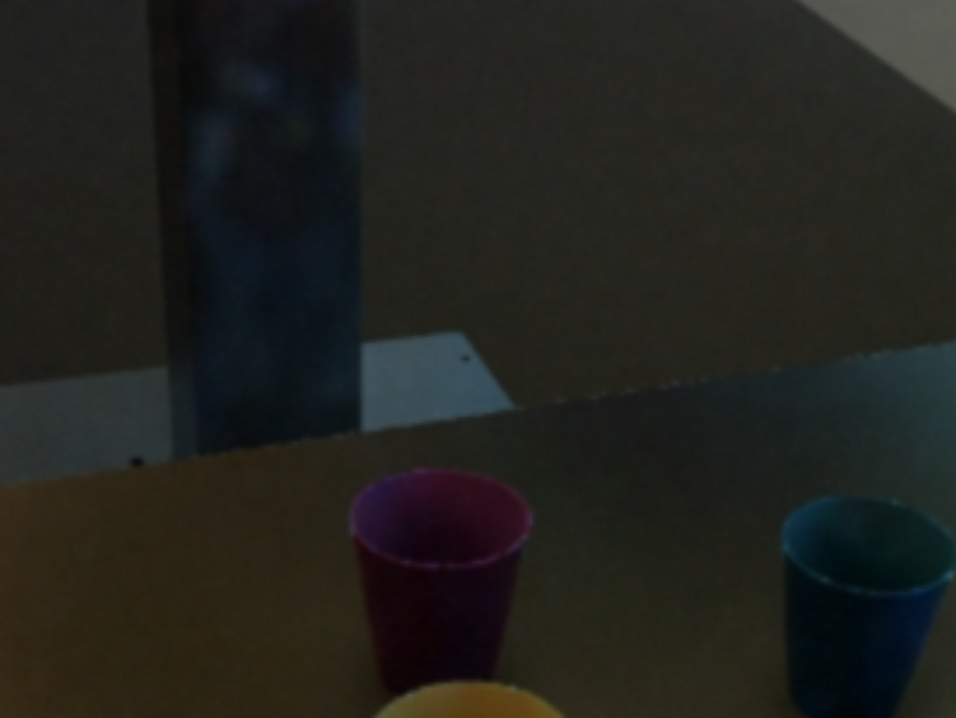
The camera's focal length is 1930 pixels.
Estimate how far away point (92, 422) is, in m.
1.825
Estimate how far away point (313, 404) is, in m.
1.610
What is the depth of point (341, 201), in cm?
152.6
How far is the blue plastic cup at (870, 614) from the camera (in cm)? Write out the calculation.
Actual size ≈ 6.6 cm
Endpoints: (784, 614), (937, 614)
Size in pixels = 937 - 784 = 153 px
Distance = focal length · actual size / size in pixels = 1930 · 6.6 / 153 = 83.3 cm
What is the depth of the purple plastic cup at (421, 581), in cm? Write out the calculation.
Actual size ≈ 7.0 cm
Endpoints: (360, 591), (521, 565)
Size in pixels = √((521 - 360)² + (591 - 565)²) = 163 px
Distance = focal length · actual size / size in pixels = 1930 · 7.0 / 163 = 82.9 cm
